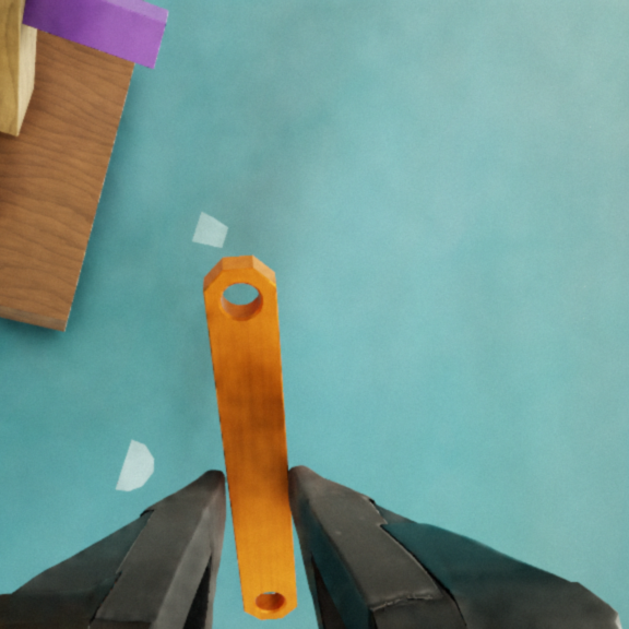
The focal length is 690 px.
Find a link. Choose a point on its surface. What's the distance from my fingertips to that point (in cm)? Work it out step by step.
Where the fingertips would meet: at (257, 468), depth ≈ 15.7 cm
Link: at (257, 491), depth ≈ 15.8 cm
Ahead = object depth − fingertip depth = 15.8 − 15.7 = 0.1 cm
Right of the fingertips ≈ 0.0 cm
Down from the fingertips ≈ 0.6 cm
Total distance = √(ahead² + right² + down²) = √(0.1² + 0.0² + 0.6²) = 0.6 cm
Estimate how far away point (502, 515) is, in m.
0.28
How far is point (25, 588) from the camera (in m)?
0.09
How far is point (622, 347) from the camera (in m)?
0.33
